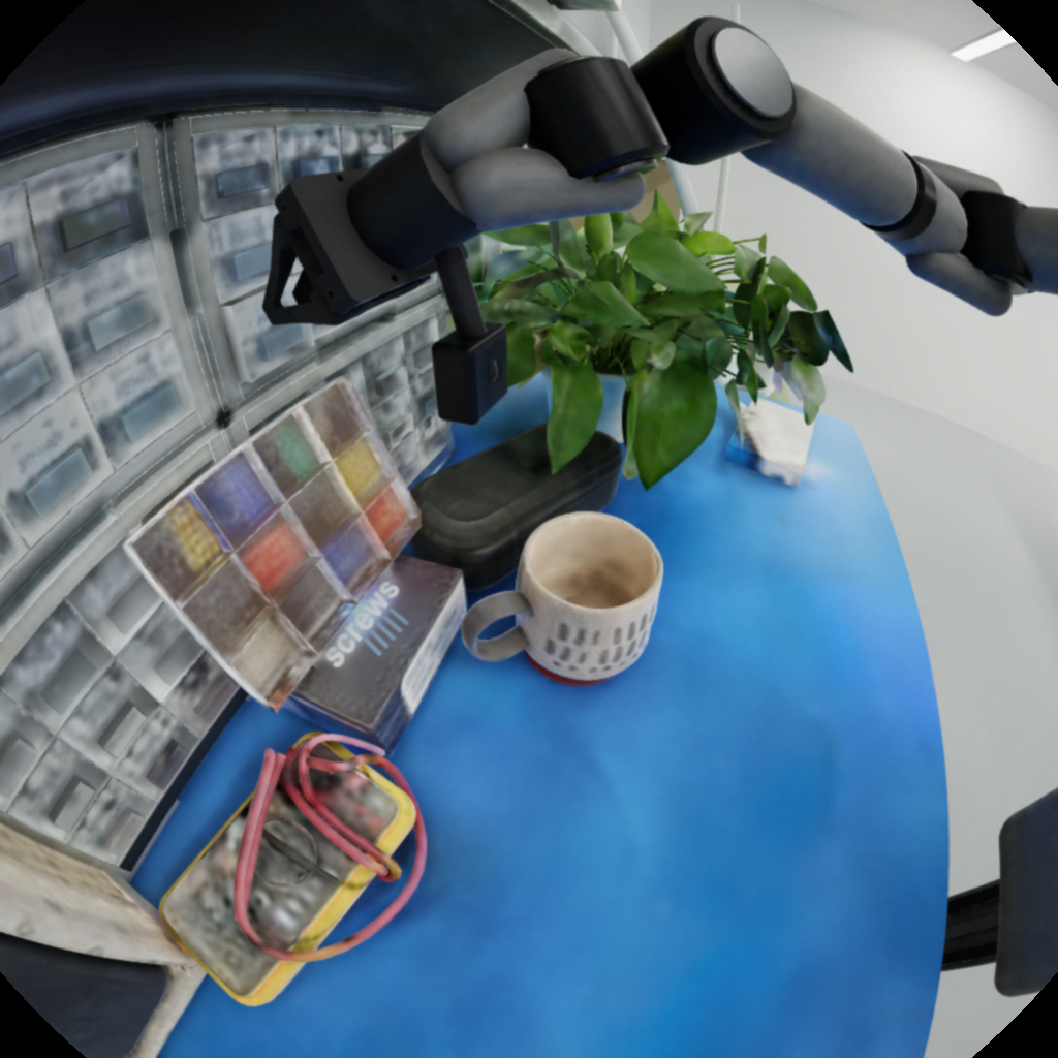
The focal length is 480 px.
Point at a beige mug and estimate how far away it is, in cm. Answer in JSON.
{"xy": [583, 625], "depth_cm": 28.3}
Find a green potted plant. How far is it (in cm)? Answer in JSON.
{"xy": [655, 376], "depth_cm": 38.0}
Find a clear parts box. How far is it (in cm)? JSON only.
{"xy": [214, 548], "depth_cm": 22.1}
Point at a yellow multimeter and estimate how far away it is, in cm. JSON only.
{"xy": [291, 908], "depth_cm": 17.3}
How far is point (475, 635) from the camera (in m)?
0.29
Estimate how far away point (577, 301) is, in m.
0.34
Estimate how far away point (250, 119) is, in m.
0.17
